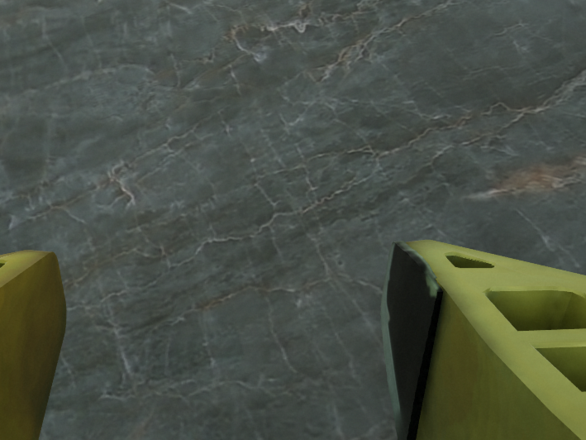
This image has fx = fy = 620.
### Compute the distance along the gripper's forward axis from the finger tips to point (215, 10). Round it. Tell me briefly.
Looks like 22 cm.

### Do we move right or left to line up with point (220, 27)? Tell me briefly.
Confirmed: left.

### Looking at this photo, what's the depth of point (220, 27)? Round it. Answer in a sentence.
Point (220, 27) sits about 29 cm away.

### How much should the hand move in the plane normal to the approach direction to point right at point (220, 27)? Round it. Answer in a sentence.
Move the gripper 1 cm left and 3 cm down.

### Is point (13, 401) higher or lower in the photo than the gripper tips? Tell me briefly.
In the photo, point (13, 401) appears lower than the gripper tips.

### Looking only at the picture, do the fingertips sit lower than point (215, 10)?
Yes.

